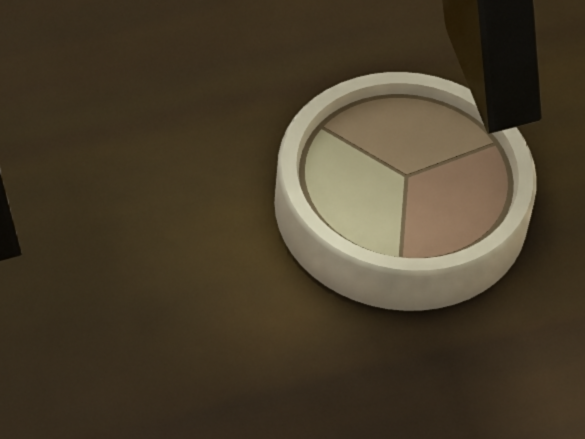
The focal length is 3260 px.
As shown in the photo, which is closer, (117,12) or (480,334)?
(480,334)

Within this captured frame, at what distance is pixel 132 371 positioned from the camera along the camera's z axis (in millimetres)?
602

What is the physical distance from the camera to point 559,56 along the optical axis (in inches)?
25.85

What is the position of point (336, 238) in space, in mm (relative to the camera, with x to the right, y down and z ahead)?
(8, 4, 607)

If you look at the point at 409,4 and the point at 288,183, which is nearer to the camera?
the point at 288,183

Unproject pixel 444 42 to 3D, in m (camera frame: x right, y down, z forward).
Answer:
(0.031, -0.036, 0.656)

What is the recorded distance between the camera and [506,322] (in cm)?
61.5

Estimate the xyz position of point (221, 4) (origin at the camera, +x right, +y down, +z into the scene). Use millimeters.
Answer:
(-14, -43, 658)

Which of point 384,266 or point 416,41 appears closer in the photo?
point 384,266

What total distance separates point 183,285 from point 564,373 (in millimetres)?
73

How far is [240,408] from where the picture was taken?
1.964 ft

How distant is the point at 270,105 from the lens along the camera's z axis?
0.643 meters

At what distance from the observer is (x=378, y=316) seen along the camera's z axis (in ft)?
2.013

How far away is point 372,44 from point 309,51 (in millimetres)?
13

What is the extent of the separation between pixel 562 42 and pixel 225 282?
9.3 cm

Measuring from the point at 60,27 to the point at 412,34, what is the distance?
71 mm

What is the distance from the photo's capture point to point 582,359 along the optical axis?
24.06 inches

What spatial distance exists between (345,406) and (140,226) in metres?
0.055

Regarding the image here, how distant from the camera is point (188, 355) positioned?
60.5 centimetres

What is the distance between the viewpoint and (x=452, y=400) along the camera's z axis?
1.979 feet

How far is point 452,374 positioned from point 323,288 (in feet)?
0.099
